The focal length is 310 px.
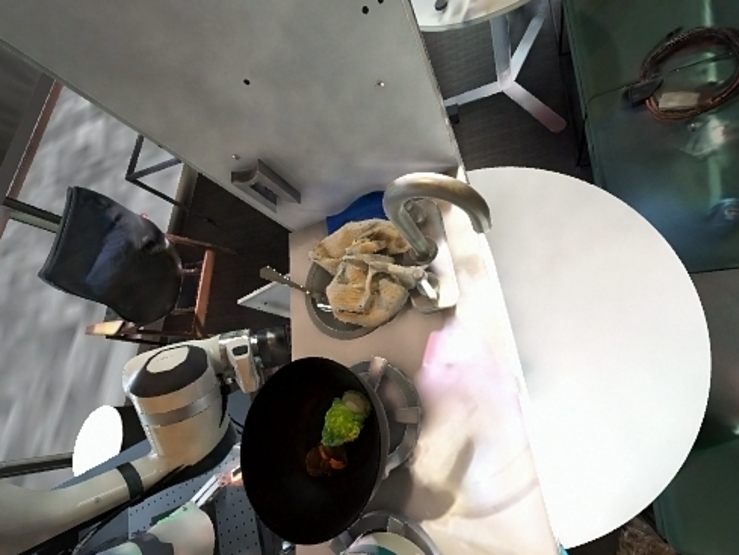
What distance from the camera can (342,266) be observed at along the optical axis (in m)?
0.45

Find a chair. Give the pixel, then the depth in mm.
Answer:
(129, 248), 1913 mm

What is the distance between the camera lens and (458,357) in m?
0.34

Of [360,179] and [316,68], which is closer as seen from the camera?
[316,68]

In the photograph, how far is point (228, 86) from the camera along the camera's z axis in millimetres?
330

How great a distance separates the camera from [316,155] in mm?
405

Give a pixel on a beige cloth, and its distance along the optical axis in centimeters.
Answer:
[361,298], 39.3 centimeters

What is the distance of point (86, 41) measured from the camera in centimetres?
29.8

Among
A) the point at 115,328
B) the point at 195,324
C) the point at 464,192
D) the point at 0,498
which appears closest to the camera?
the point at 464,192

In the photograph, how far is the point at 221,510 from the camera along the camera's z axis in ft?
2.60

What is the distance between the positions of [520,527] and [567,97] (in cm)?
207.5

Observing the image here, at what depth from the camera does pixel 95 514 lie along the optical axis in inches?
15.51

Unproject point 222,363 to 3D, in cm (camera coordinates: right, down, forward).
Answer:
(-22.4, 14.6, 52.7)

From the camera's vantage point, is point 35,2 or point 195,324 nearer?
point 35,2

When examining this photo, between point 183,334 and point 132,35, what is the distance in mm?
2226

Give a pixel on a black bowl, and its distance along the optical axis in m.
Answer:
(325,501), 0.321 m

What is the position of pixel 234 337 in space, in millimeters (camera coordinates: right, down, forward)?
(-213, 108, 550)

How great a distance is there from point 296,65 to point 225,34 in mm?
55

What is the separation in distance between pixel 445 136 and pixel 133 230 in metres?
2.08

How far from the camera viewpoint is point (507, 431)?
0.946 ft
